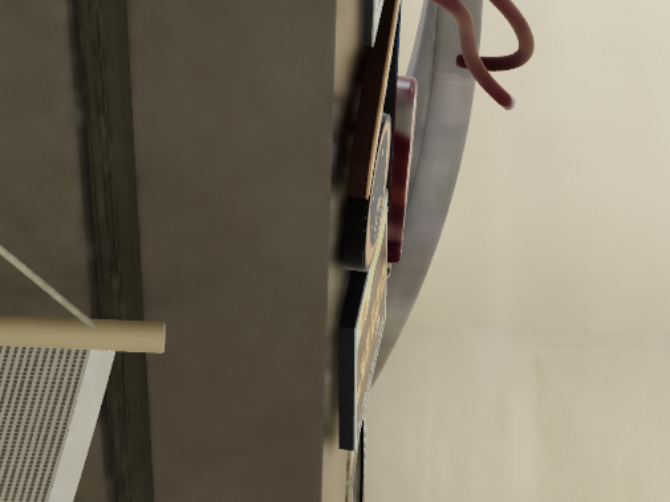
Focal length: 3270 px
Judge whether the rectangular fridge magnet at pixel <357, 368> lies more than 80 cm away from the camera. Return a boolean. Answer: true
I need to know if the spot at pixel <397, 349> is closer than 200 cm to the camera. Return a boolean. Answer: false
For this image, is the spot at pixel <657, 186> less than 200 cm away from the camera? Return a boolean. Answer: false
Tell me the distance from the viewpoint to the spot at pixel <660, 251>. Answer: approx. 300 cm
Estimate, in the real 3D scene, the distance from the spot at pixel <238, 343> to the rectangular fridge magnet at pixel <357, 368>. Answer: approx. 7 cm
